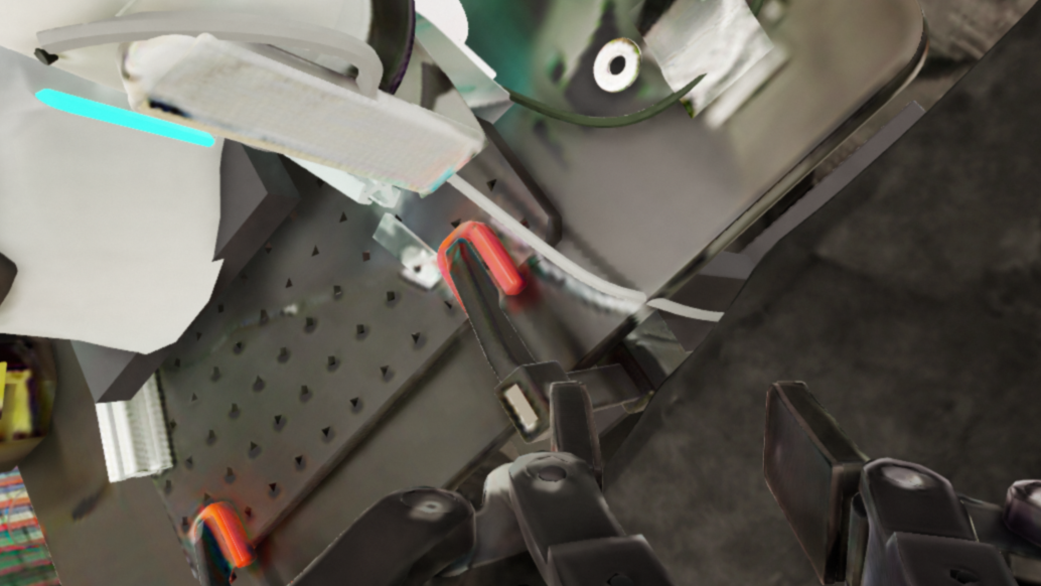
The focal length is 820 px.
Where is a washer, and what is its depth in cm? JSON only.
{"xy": [614, 82], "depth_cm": 34.0}
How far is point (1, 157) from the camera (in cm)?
31.9
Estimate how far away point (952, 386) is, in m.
0.252
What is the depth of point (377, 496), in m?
0.411
